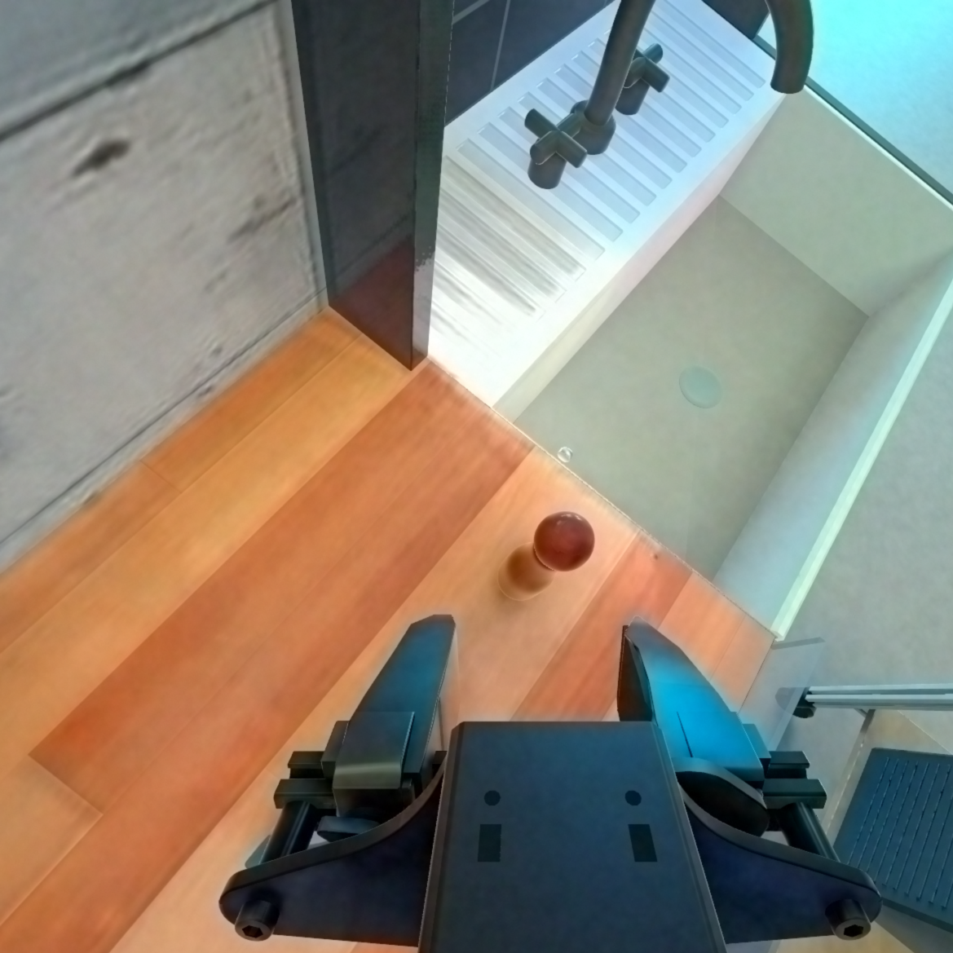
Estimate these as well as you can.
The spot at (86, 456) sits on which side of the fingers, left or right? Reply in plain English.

The side of the gripper that the spot at (86, 456) is on is the left.

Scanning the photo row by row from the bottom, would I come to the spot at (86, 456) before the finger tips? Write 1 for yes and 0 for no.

0.

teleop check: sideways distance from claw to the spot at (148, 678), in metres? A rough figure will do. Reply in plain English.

Relative to the jaws, the side-to-side position of the spot at (148, 678) is 0.13 m left.

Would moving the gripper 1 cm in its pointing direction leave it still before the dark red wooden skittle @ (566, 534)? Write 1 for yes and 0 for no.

1

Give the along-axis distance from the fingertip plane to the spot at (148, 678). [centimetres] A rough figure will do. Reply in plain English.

Ignoring sideways offset, the spot at (148, 678) is ahead of the fingertips along the gripper's pointing direction by 3 cm.

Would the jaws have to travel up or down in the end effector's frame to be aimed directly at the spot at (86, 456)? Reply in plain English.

For pointing at the spot at (86, 456), the required vertical shift in gripper coordinates is up.

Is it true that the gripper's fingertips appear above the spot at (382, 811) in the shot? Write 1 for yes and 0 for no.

1.

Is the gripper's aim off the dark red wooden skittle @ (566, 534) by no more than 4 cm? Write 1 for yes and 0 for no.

1

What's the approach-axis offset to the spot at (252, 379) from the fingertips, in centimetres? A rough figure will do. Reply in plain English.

For the fingertips to be even with the spot at (252, 379), the arm must advance 11 cm.

